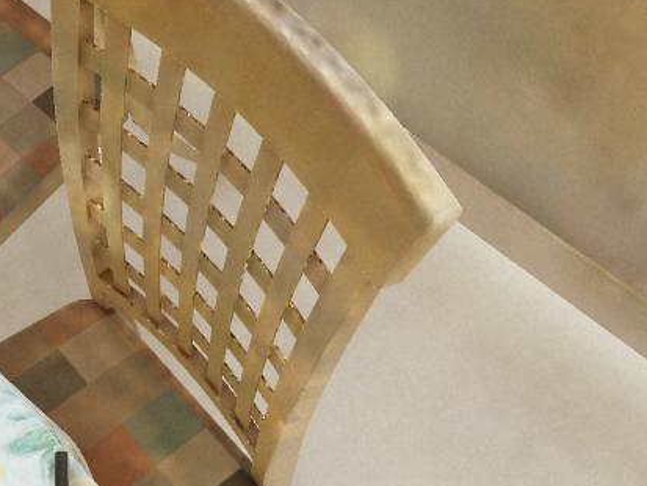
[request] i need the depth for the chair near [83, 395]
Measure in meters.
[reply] ~0.985 m
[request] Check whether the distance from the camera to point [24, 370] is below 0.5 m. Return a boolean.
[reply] false
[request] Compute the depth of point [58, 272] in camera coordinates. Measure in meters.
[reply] ~1.587 m
